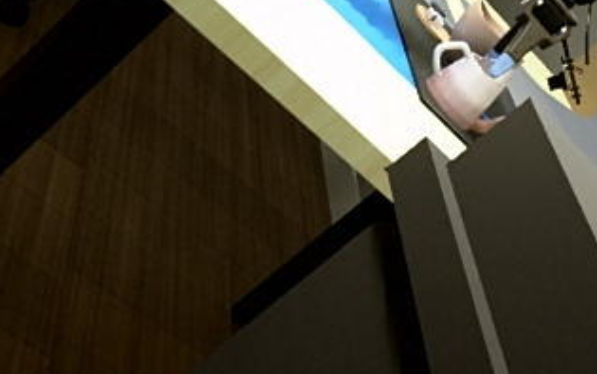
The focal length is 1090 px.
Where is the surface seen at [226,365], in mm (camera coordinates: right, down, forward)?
(-49, 122, 750)

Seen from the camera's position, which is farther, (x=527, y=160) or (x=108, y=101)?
(x=108, y=101)

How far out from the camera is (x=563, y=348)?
1.693 ft

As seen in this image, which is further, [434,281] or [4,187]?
[4,187]

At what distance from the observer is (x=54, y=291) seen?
1707 millimetres

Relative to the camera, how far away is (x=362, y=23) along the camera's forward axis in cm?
100.5

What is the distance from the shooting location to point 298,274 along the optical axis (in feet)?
6.585

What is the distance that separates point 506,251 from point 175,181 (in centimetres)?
169.9

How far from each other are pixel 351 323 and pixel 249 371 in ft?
0.305

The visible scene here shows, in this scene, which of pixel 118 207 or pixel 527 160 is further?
pixel 118 207

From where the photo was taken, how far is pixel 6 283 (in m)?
1.635

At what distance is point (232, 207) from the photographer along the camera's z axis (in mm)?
2378

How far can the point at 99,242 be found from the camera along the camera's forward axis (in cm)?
189.4

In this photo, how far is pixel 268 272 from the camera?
2.306 m

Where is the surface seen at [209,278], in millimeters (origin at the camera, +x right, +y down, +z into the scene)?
(-168, 173, 2100)

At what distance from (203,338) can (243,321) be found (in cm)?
13.6

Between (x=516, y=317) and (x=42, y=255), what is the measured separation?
1295mm
